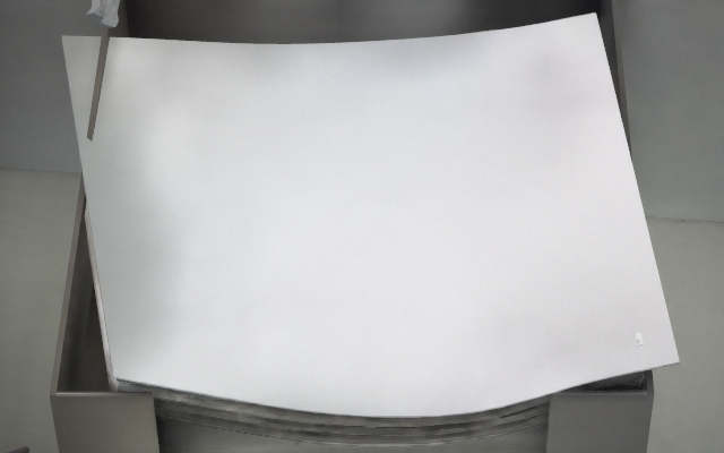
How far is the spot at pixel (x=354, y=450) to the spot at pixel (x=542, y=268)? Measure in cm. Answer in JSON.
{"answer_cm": 6.3}
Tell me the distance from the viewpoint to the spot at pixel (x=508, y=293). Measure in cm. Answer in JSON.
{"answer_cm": 53.5}
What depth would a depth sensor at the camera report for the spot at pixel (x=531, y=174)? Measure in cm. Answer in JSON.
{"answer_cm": 56.0}
